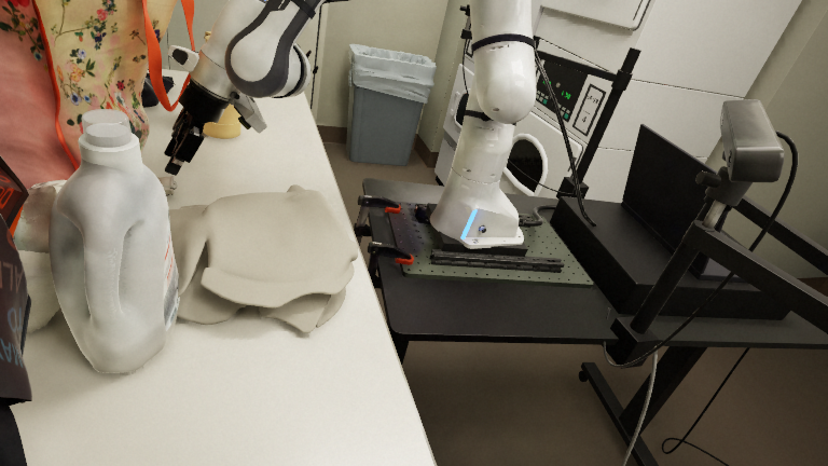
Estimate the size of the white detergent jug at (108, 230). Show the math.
Real span: about 27.6 cm
Endpoints: (96, 146), (128, 371)
Span in the image = sqrt((128 - 96)^2 + (371 - 146)^2) = 227 px
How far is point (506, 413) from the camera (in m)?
1.82
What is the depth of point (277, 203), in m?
0.83
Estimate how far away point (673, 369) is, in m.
1.55
